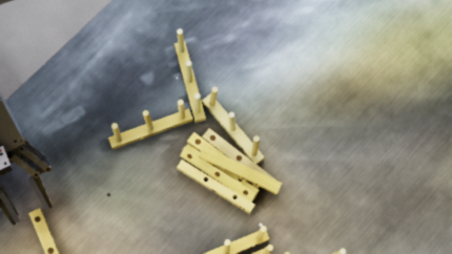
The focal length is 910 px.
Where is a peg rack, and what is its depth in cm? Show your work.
Position in the image: (191, 88)
Edge pixels: (176, 30), (201, 121)
Apparent span = √((201 − 176)² + (121 − 30)²) = 94 px
Physical span ≈ 15.4 cm
Distance = focal length × physical span ÷ apparent span = 910 × 15.4 ÷ 94 = 149.1 cm
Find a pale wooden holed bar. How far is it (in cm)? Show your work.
Position in the image: (237, 186)
Edge pixels: (182, 149), (255, 196)
Apparent span = √((255 − 182)² + (196 − 149)²) = 87 px
Physical span ≈ 13.6 cm
Distance = focal length × physical span ÷ apparent span = 910 × 13.6 ÷ 87 = 142.3 cm
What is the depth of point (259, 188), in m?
1.438
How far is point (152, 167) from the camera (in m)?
1.438
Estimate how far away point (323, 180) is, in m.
1.448
